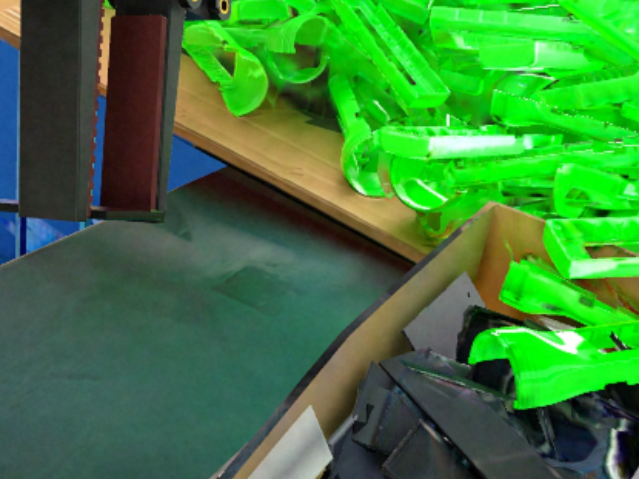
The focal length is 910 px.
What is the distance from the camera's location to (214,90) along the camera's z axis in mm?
783

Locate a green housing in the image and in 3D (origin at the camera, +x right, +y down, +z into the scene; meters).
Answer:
[536, 376], at (0.100, 0.063, 0.416)

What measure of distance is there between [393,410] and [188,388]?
12.6 centimetres

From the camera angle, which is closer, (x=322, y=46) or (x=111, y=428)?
(x=111, y=428)

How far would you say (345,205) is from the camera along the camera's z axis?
658mm

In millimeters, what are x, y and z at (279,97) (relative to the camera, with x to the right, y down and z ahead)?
(-34, -120, 776)

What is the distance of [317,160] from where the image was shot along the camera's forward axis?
28.06 inches

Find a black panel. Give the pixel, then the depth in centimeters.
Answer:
[510, 453], 38.8 centimeters

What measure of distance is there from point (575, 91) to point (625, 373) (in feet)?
0.91

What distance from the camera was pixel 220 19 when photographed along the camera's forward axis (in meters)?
0.33

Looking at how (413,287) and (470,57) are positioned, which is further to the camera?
(470,57)

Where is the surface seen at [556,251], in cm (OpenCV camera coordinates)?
(13.4, 0.7, 50.9)

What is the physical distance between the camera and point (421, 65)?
0.71m

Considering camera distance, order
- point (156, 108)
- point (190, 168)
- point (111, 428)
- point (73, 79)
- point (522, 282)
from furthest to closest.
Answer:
1. point (190, 168)
2. point (522, 282)
3. point (111, 428)
4. point (156, 108)
5. point (73, 79)

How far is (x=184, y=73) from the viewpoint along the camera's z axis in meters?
0.80

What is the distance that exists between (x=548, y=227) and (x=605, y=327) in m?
0.08

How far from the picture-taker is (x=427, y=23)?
0.77 meters

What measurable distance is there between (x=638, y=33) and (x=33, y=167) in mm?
488

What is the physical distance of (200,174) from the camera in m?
1.12
